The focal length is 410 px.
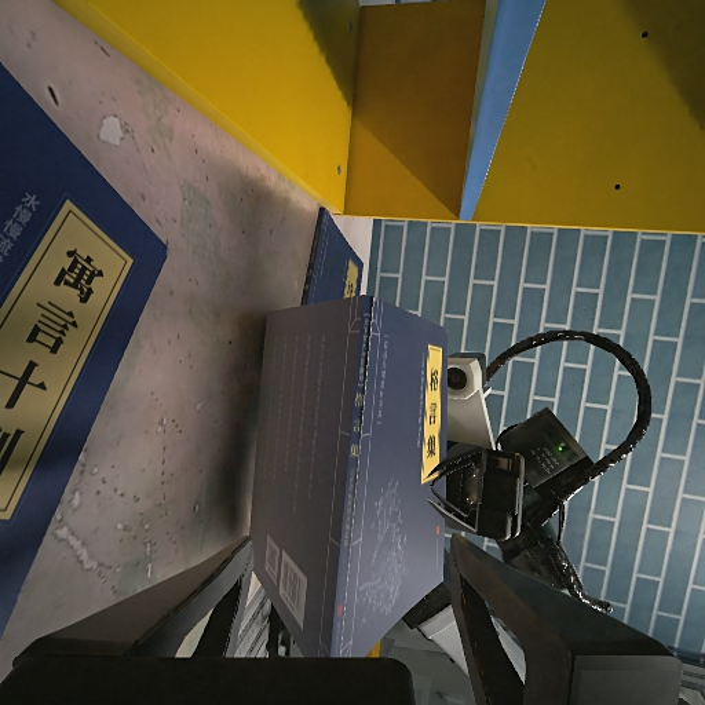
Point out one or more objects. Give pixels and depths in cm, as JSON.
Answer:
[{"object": "blue book", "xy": [343, 517], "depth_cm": 19.0}]

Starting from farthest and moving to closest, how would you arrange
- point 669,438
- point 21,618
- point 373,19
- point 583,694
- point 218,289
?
point 669,438, point 373,19, point 218,289, point 21,618, point 583,694

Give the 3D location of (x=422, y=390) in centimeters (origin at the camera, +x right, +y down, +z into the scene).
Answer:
(4.5, 2.4, 26.2)

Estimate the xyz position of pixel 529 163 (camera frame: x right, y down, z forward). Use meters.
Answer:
(0.169, -0.181, 0.389)

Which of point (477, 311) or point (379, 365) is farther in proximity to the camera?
point (477, 311)

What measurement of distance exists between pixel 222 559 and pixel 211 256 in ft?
0.52

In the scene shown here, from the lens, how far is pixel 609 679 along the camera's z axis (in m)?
0.07

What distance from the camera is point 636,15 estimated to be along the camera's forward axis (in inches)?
14.00

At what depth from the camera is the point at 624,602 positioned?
2.303 feet

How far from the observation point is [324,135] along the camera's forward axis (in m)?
0.34

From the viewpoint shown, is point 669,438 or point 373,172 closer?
point 373,172

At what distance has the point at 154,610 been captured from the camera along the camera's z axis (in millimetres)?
87

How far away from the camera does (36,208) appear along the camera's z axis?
117 mm

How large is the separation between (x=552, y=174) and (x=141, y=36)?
0.36m

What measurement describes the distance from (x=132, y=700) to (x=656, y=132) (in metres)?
0.50

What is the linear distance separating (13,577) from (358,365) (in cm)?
13.9

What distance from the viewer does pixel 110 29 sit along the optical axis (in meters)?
0.14

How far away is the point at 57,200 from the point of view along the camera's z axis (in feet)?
0.40
